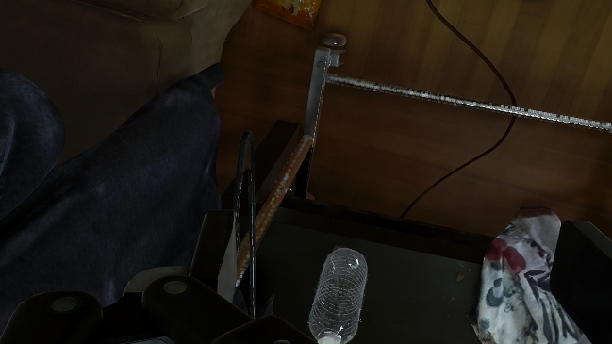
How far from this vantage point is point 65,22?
0.85 metres

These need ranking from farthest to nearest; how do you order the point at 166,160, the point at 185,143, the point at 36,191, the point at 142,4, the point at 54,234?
the point at 142,4, the point at 185,143, the point at 166,160, the point at 36,191, the point at 54,234

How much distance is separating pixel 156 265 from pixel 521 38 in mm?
911

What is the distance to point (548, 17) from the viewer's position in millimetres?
1156

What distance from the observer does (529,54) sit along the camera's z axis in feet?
3.90

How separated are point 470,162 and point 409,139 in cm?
13.8

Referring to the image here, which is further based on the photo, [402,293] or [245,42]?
[245,42]

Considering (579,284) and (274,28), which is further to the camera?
(274,28)

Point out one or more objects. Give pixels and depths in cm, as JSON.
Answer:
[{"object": "hanger", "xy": [247, 158], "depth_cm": 65.5}, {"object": "water bottle", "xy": [336, 288], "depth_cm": 79.4}, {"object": "clothes rack", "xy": [297, 158], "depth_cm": 108.9}]

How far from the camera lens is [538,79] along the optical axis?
1.20 meters

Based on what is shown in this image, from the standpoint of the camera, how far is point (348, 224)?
935 mm

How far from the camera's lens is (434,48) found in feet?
3.99

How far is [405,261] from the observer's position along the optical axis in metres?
0.90

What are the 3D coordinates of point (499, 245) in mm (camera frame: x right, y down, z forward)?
(286, 109, 888)

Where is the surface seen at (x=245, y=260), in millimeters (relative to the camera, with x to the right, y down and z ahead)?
(-77, 113, 770)

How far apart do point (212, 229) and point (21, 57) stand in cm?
85.7

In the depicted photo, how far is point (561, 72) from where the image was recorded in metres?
1.19

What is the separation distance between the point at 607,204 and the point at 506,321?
0.57 m
